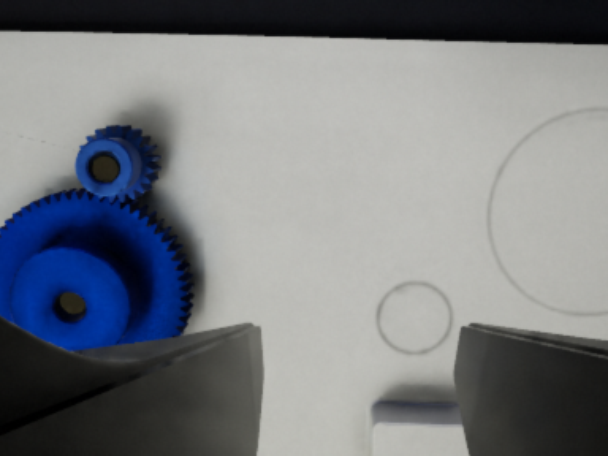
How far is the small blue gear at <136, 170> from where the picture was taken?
197 millimetres
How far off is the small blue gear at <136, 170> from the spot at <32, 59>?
48 millimetres
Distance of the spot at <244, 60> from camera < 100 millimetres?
no
